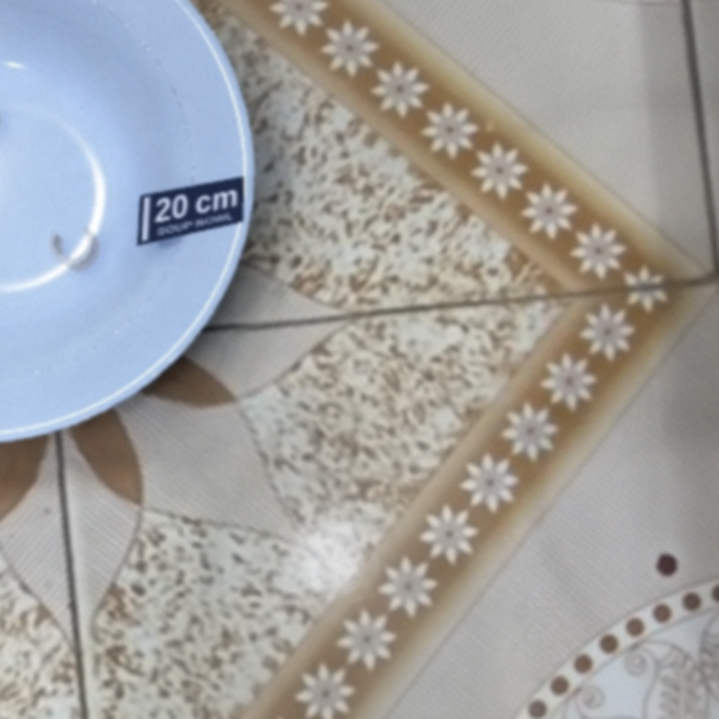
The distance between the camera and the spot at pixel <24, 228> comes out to 41.8 cm.
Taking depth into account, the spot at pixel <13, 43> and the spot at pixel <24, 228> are 7.1 cm apart.
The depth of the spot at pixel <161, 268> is 39.5 cm.
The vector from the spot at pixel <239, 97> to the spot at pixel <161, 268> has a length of 7.0 cm.
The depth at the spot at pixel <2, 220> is 41.8 cm.
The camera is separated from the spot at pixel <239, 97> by 39.7 cm.
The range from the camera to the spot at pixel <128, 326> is 38.7 cm.
